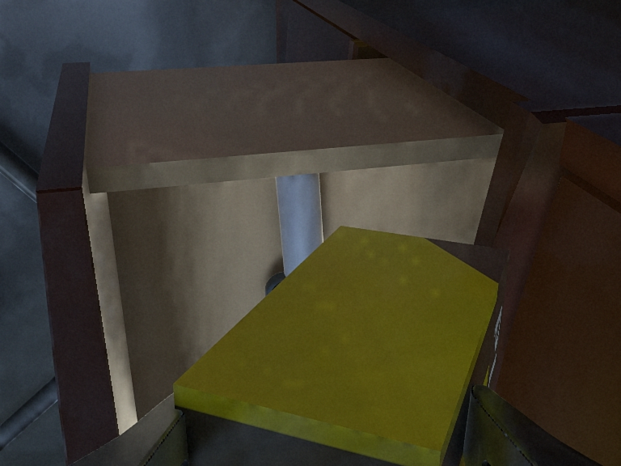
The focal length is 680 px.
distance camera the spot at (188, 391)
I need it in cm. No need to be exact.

14

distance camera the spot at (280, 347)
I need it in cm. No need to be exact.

15

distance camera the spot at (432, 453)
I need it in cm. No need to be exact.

12

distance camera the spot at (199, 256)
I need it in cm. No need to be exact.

42

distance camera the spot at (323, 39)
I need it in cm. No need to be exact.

49

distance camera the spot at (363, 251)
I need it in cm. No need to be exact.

20

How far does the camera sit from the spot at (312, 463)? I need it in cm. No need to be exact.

13

